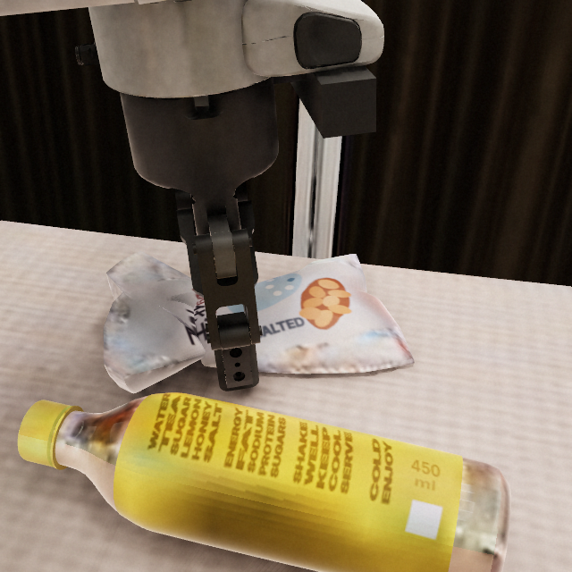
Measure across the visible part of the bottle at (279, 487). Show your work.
Real span ≈ 18.7 cm
Edge pixels: (57, 436), (508, 540)
Span in the image = √((508 − 57)² + (540 − 436)²) = 463 px
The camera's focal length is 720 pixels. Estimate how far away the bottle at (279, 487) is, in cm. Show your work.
Depth = focal length × real span / span in the image = 720 × 18.7 / 463 = 29.1 cm
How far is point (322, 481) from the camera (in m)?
0.28
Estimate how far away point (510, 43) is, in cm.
89.3
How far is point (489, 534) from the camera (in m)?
0.26
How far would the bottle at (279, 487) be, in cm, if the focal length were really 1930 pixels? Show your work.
Depth = focal length × real span / span in the image = 1930 × 18.7 / 463 = 78.0 cm
